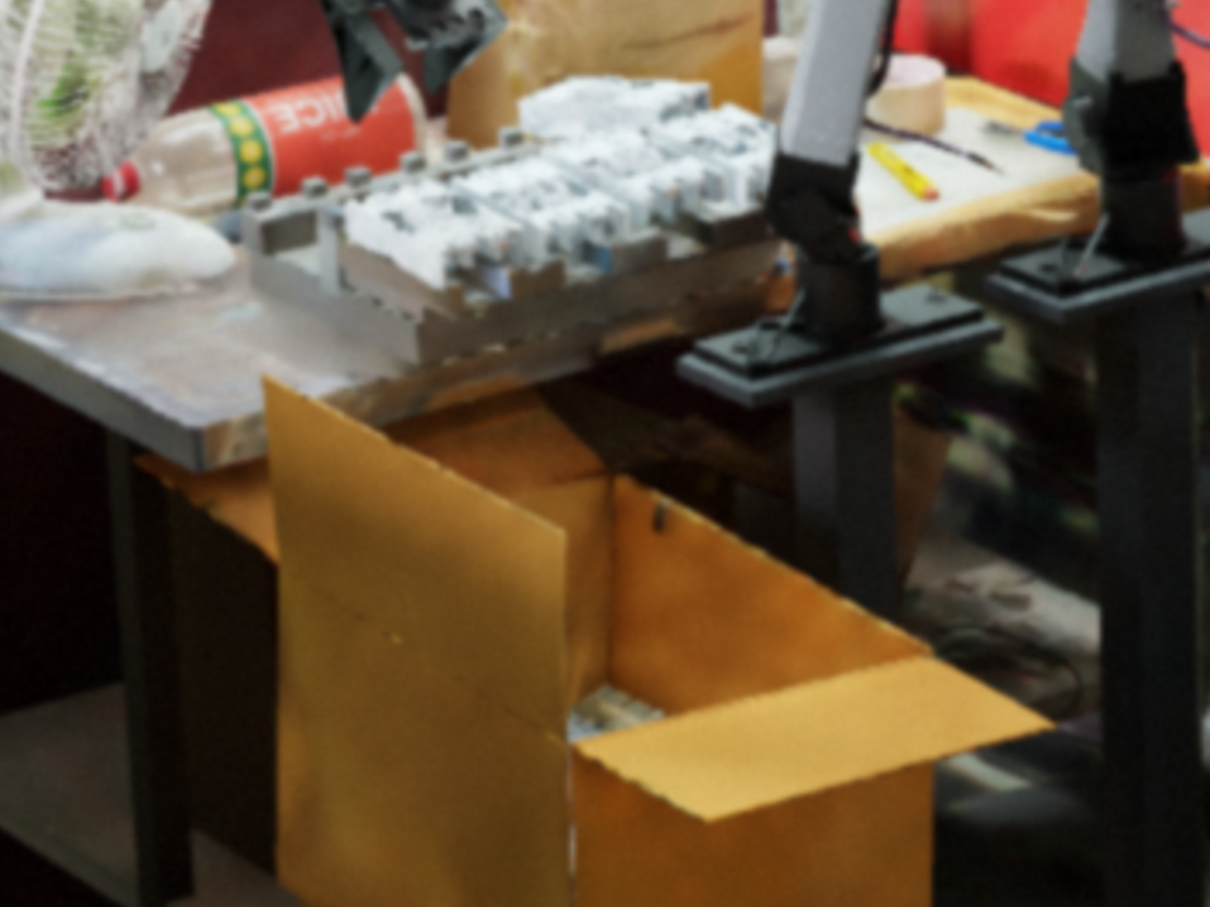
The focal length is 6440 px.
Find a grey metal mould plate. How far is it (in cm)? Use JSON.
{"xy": [537, 297], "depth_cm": 475.1}
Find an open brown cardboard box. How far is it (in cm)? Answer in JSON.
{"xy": [482, 661], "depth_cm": 442.4}
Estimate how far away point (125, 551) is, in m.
4.806
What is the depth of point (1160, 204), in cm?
479.9
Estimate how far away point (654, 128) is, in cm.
492.3
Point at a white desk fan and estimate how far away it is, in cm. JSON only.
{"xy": [32, 1], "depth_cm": 495.8}
